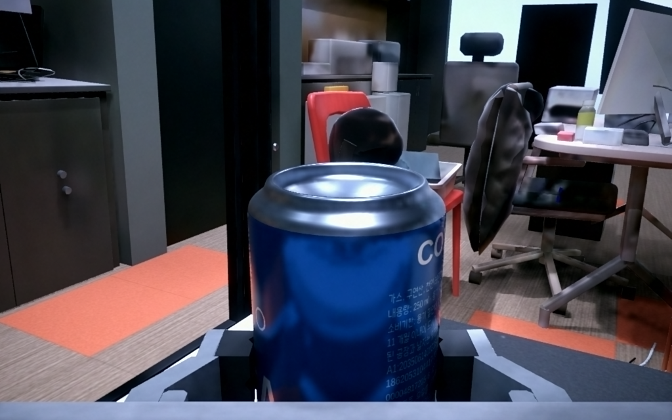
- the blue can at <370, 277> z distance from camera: 0.12 m.
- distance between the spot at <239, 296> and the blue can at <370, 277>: 0.43 m.
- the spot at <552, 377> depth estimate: 0.42 m.
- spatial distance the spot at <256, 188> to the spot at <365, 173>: 0.34 m.
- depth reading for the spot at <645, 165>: 1.80 m.
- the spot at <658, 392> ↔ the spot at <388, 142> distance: 1.54 m.
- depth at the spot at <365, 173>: 0.16 m.
